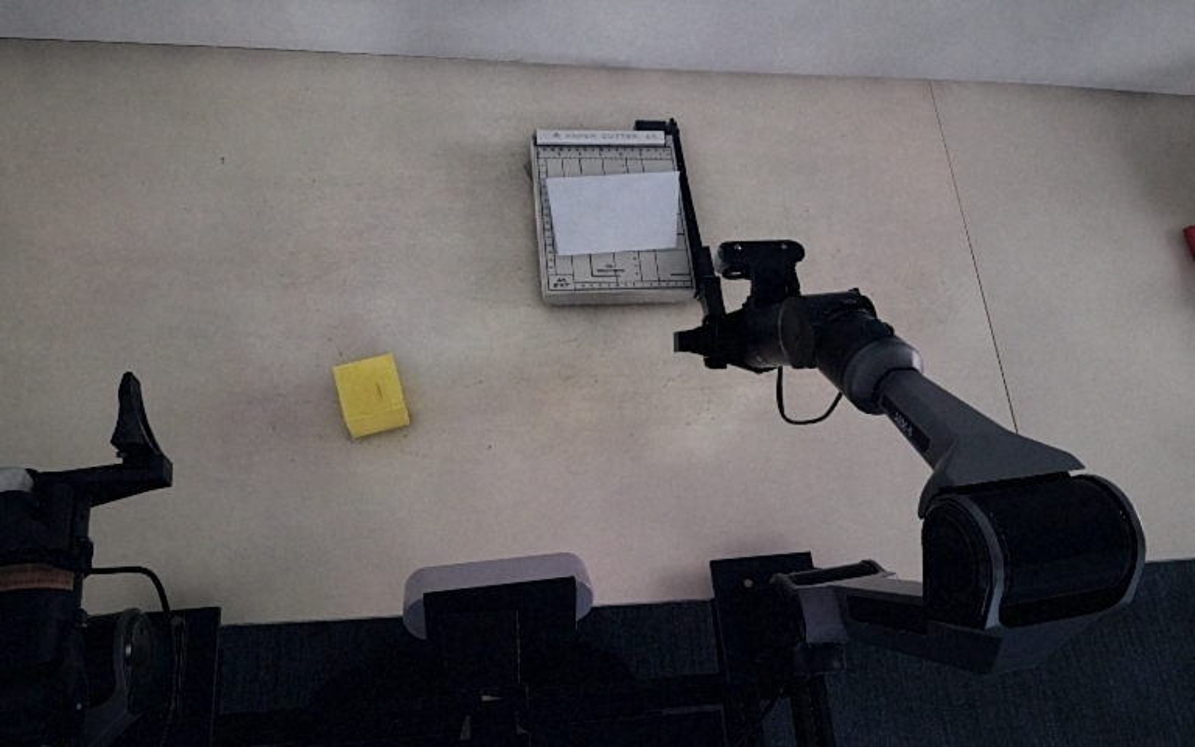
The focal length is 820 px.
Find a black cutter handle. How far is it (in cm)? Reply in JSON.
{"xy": [711, 299], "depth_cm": 92.0}
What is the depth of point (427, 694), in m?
1.304
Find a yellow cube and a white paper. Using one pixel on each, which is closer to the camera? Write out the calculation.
Yellow cube: at (360, 397), depth ≈ 82.7 cm
White paper: at (616, 212), depth ≈ 97.6 cm
Comparison: 82.7 < 97.6
Closer: yellow cube
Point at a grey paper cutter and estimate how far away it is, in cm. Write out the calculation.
Pixel: (598, 154)
Edges: (536, 225), (687, 205)
Size in pixels = √((687 − 536)² + (225 − 205)²) = 152 px
True size ≈ 18.7 cm
Depth = focal length × true size / size in pixels = 820 × 18.7 / 152 = 100.9 cm
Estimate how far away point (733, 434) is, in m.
0.934
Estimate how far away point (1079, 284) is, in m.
1.083
